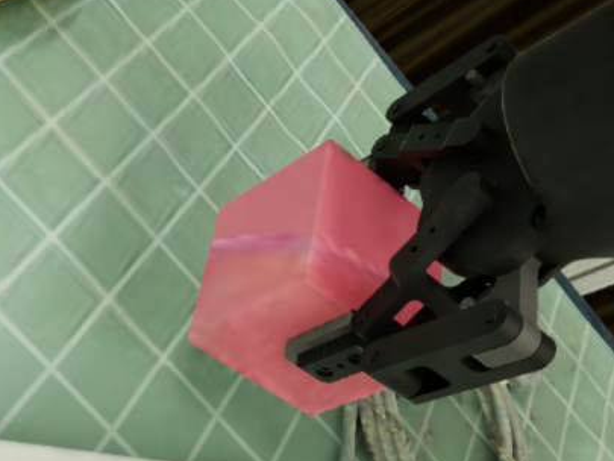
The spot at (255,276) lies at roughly 13.9 inches from the camera.
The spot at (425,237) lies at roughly 12.5 inches from the camera.
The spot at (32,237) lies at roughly 16.4 inches from the camera.
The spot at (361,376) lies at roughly 14.6 inches from the camera.
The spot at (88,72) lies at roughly 18.9 inches from the camera.
